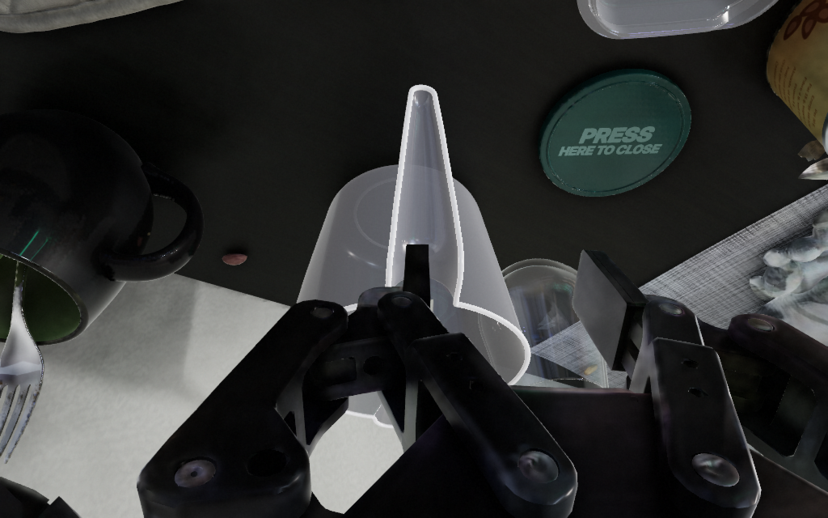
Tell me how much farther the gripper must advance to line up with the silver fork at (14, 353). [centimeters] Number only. 7.5
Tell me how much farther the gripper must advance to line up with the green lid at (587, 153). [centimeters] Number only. 15.3
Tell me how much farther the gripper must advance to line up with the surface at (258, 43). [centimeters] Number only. 13.2
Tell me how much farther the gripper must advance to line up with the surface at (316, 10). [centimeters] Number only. 12.5
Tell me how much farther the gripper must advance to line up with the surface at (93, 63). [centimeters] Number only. 13.6
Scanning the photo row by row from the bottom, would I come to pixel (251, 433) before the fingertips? yes
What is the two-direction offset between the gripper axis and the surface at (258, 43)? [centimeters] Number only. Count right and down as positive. -10.9, -6.9
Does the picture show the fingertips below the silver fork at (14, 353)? no
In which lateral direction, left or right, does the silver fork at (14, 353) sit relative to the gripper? left
